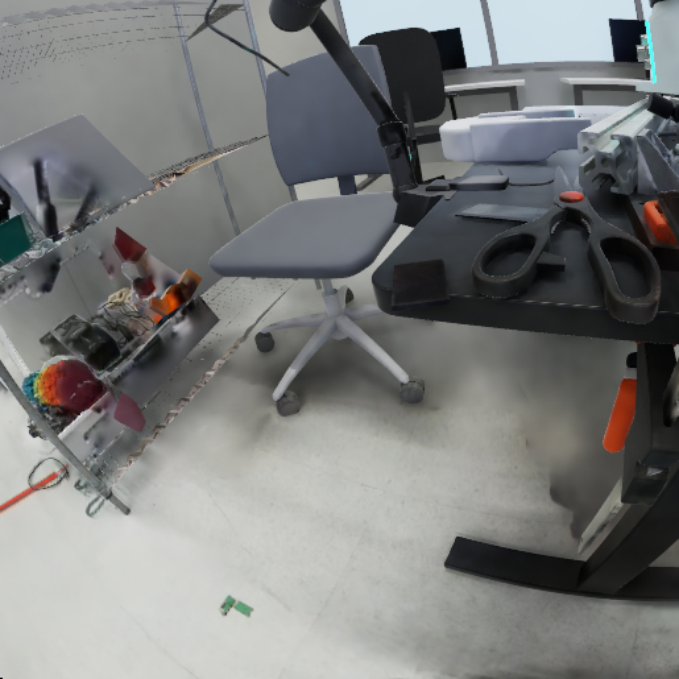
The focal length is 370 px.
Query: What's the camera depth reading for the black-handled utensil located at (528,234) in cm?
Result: 16.8 cm
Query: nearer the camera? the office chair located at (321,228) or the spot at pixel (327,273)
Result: the spot at pixel (327,273)
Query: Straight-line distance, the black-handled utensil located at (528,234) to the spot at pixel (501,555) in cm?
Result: 67.7 cm
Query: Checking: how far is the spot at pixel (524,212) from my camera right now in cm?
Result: 20.6 cm
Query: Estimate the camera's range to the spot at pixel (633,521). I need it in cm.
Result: 32.0 cm
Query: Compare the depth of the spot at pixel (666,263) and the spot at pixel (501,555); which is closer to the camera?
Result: the spot at pixel (666,263)
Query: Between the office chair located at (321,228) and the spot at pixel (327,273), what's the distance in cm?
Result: 19.3 cm
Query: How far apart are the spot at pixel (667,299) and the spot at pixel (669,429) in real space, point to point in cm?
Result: 5.7 cm
